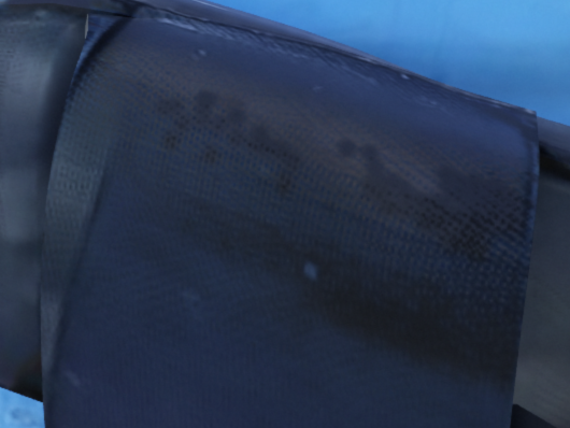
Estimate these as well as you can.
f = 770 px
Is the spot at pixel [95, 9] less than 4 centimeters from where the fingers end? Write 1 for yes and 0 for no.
0
